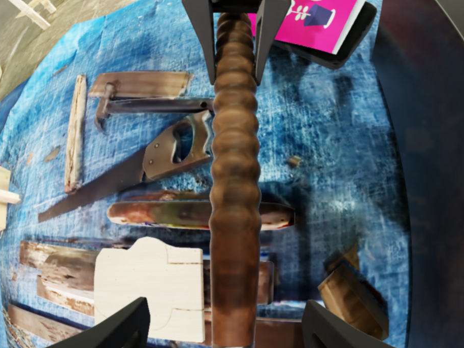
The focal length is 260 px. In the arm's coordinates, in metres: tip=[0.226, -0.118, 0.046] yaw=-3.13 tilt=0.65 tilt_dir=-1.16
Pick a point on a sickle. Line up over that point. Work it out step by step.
Sickle: at (240, 267)
Spot straight below the gripper: (244, 300)
Gap right in the picture ≈ -0.002 m
Gap up in the picture ≈ 0.019 m
Picture right, in the arm's axes = (cos(yaw), sin(yaw)) = (cos(-3.13), sin(-3.13)) = (-1.000, -0.012)
Picture up, in the arm's axes = (-sin(yaw), cos(yaw)) = (0.012, -1.000)
Move = gap right × picture right + gap up × picture up = -0.002 × (-1.000, -0.012) + 0.019 × (0.012, -1.000) = (0.002, -0.019) m
Goal = tip + move = (0.226, -0.118) + (0.002, -0.019) = (0.228, -0.137) m
Length of the move = √(0.002² + (-0.019)²) = 0.019 m
Lined up to begin with (within 0.02 m)? 0.019 < 0.02, so yes
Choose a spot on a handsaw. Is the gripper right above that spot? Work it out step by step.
Handsaw: at (165, 152)
Spot straight below the gripper: (244, 300)
Gap right in the picture ≈ -0.182 m
Gap up in the picture ≈ 0.202 m
Picture right, in the arm's axes = (cos(yaw), sin(yaw)) = (cos(-3.13), sin(-3.13)) = (-1.000, -0.012)
Picture up, in the arm's axes = (-sin(yaw), cos(yaw)) = (0.012, -1.000)
Move = gap right × picture right + gap up × picture up = -0.182 × (-1.000, -0.012) + 0.202 × (0.012, -1.000) = (0.184, -0.200) m
Goal = tip + move = (0.226, -0.118) + (0.184, -0.200) = (0.410, -0.318) m
Length of the move = √(0.184² + (-0.200)²) = 0.272 m
Lined up (within 0.02 m)? 0.272 ≥ 0.02, so no
